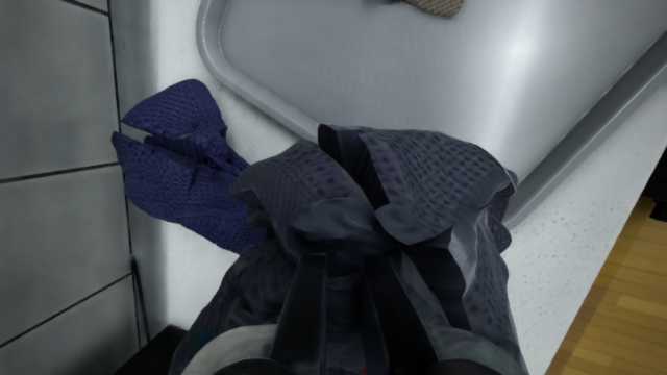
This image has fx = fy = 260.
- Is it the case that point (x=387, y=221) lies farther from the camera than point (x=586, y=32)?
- No
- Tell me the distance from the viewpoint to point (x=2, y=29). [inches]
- 10.2 in
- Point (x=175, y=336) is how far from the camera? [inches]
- 17.6 in
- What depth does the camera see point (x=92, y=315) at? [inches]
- 16.2 in
